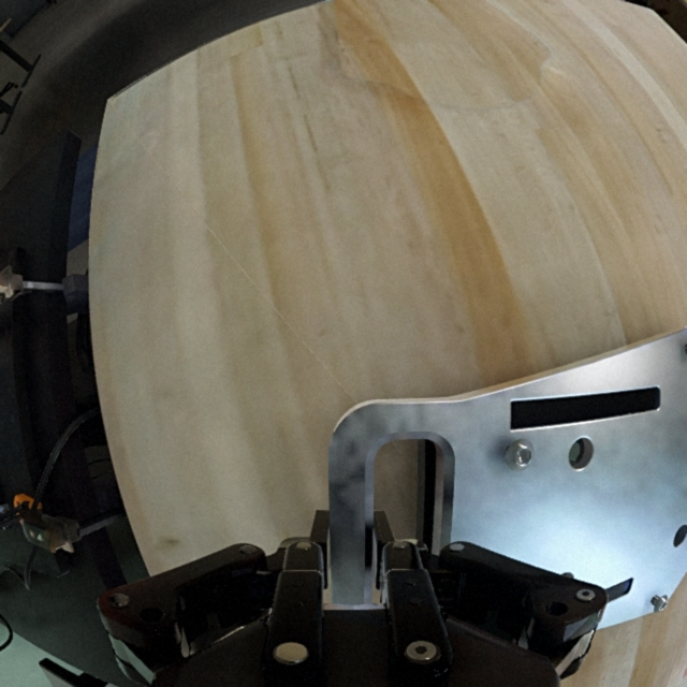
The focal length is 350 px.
Input: Give me the depth of the spot at x=97, y=360. Answer in centimeters. Format: JSON
Output: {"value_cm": 21.8}
Input: The spot at x=418, y=154 and the spot at x=5, y=441: distance? Answer in centimeters. Format: JSON
Output: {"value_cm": 40.1}
Input: The spot at x=69, y=150 is how far from the spot at x=543, y=492? Answer in centimeters. Format: JSON
Output: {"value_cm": 48.2}
Input: How far off is the spot at x=470, y=512 from the spot at x=97, y=360? Answer in centimeters. Format: JSON
Output: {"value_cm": 26.4}
Input: Is the spot at x=69, y=150 nearer to the camera than the spot at x=470, y=512, or the other way round? Format: JSON
Output: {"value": "spot at x=470, y=512"}
Input: How far from the camera would you say the spot at x=5, y=441 is? Answer in centimeters. Format: JSON
Output: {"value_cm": 19.0}
